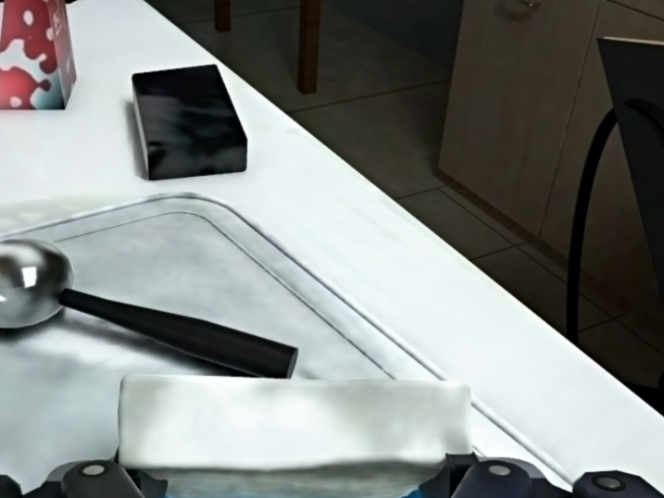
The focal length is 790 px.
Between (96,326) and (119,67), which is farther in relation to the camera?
(119,67)

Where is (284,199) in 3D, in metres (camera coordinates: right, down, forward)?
(-0.031, -0.032, 0.509)

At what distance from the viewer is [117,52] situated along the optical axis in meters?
0.71

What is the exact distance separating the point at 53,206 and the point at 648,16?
5.045 ft

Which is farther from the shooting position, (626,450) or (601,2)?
(601,2)

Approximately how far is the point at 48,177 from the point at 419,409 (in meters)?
0.42

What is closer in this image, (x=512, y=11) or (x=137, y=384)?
(x=137, y=384)

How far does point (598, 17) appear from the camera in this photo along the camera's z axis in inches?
71.15

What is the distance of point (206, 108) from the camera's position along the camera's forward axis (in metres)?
0.55

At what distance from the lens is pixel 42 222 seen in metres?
0.46

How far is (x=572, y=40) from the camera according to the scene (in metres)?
1.88

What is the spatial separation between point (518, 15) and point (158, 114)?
164.4 centimetres

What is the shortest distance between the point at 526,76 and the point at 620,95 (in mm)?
970

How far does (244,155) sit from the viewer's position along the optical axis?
0.53 metres

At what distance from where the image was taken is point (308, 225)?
1.589 feet

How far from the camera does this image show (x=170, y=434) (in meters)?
0.15

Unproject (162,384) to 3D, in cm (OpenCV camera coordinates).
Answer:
(-3.4, 2.7, 15.6)
